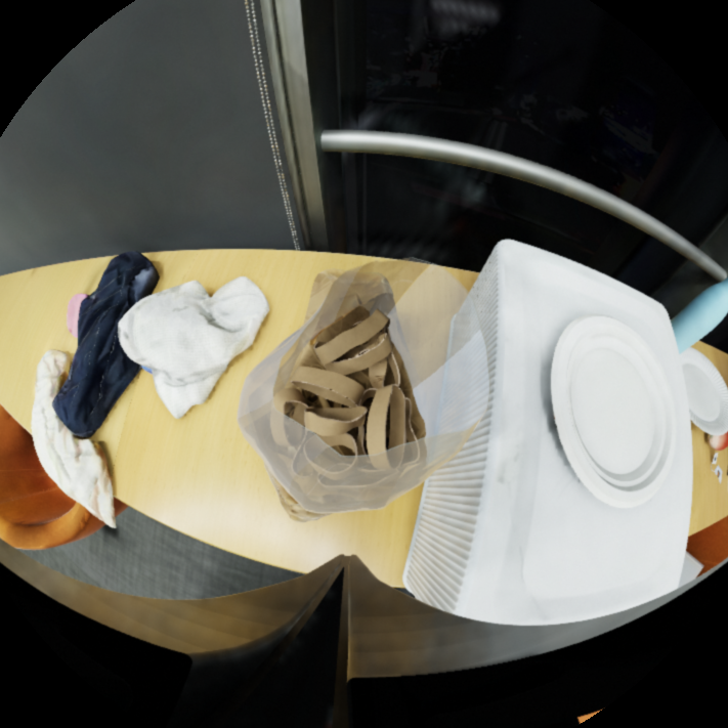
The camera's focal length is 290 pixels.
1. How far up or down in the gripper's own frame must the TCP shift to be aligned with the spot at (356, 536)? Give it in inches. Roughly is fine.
Move the gripper 7 inches down.
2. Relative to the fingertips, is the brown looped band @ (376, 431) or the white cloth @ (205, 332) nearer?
The brown looped band.
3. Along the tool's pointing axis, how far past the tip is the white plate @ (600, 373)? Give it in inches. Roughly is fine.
Roughly 5 inches.
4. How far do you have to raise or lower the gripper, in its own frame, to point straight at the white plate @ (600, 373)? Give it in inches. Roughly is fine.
Up 1 inch.
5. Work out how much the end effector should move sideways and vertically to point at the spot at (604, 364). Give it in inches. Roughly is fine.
Right 9 inches and up 1 inch.
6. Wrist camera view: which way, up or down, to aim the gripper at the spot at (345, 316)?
Up.
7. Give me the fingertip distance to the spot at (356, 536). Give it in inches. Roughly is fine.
Roughly 10 inches.
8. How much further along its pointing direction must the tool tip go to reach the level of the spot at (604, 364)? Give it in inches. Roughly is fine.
Roughly 5 inches.
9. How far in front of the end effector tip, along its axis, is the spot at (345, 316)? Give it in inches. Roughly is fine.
Roughly 6 inches.
